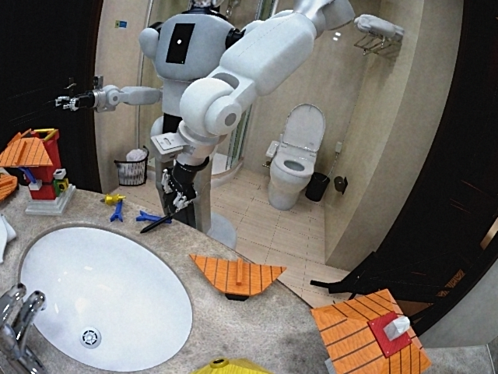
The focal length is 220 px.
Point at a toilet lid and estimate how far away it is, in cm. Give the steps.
Position in the image: (299, 130)
Edges: (298, 147), (312, 104)
Apparent size = √((312 − 298)² + (147 − 104)²) = 45 px
True size ≈ 44.7 cm
Depth = focal length × true size ÷ apparent size = 220 × 44.7 ÷ 45 = 218.5 cm
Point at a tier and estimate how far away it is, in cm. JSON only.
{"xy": [377, 337], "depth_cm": 21.1}
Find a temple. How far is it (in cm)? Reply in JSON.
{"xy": [51, 175], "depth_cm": 44.9}
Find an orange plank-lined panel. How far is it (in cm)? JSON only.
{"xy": [229, 281], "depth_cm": 42.5}
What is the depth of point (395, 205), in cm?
125.9
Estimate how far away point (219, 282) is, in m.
0.418
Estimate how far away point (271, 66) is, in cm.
30.6
